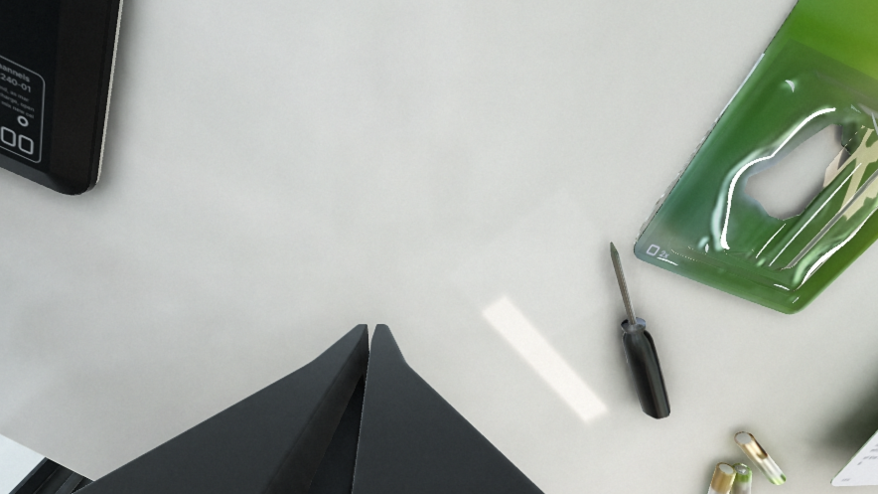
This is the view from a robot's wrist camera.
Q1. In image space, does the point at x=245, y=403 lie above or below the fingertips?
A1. below

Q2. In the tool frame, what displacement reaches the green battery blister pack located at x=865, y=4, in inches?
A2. right 5.4 in, up 3.4 in, forward 1.5 in

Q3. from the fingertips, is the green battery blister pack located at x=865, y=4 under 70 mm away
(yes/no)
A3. no

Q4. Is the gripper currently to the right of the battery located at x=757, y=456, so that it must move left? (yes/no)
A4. no

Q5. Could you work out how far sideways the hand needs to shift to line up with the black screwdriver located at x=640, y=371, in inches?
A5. right 4.2 in

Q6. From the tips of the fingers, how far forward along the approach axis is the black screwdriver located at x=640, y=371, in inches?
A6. 1.2 in

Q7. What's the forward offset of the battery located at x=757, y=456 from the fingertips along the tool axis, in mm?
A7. 29 mm

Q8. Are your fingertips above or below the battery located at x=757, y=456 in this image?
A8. above

